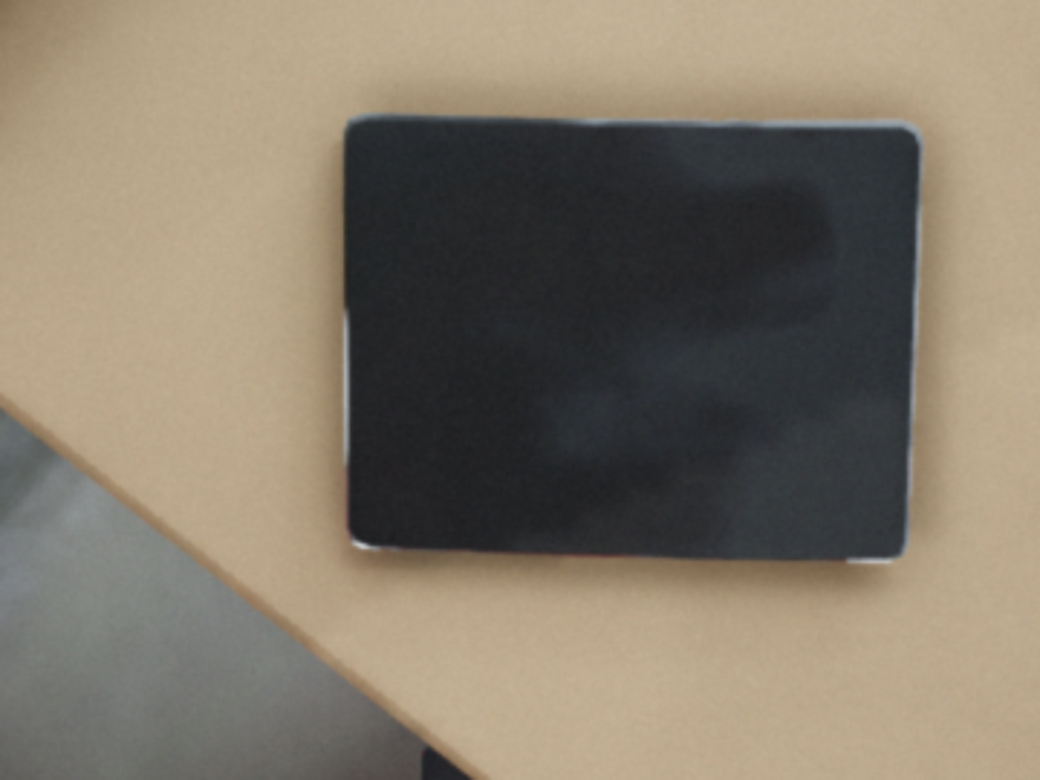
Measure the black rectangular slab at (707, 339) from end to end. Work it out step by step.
True size ~ 7.2 cm
Opposite edges: (343, 332), (915, 343)
Apparent size = sqrt((915 - 343)**2 + (343 - 332)**2) = 572 px
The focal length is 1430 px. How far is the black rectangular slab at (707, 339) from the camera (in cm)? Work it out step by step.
Distance = focal length * true size / apparent size = 1430 * 7.2 / 572 = 18.0 cm
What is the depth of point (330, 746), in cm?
113.7
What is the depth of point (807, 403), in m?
0.18
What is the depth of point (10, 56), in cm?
17.9
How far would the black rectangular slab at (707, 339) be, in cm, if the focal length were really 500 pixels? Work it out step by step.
Distance = focal length * true size / apparent size = 500 * 7.2 / 572 = 6.3 cm
